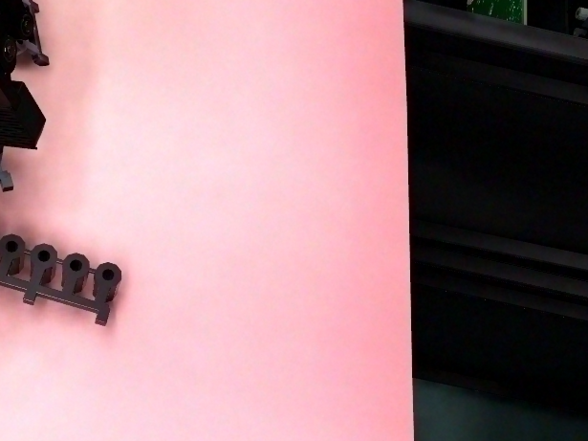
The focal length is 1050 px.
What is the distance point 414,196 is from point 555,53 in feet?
0.71

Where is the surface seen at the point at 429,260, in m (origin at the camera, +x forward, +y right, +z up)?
(0.887, 0.112, -0.033)

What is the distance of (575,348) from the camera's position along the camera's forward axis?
1.04 m

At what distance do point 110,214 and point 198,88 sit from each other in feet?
0.19

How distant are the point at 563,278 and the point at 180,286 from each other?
2.089ft

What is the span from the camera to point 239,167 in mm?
356

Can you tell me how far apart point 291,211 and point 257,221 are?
1.2 cm

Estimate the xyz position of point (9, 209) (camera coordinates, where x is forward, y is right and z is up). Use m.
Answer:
(0.329, -0.090, 0.004)

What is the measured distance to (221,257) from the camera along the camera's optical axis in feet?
1.12

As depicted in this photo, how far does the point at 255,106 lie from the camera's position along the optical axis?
368mm

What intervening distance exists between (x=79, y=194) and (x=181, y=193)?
0.109 ft

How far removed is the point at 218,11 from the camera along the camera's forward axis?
1.254 ft

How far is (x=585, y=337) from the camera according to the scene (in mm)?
1016

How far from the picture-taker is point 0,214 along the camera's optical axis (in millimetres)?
327

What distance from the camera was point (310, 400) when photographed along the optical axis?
32.7cm

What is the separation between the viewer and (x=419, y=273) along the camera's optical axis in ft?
3.04

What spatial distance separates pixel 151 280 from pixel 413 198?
513mm

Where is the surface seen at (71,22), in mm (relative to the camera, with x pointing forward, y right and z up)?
(365, -78, 70)
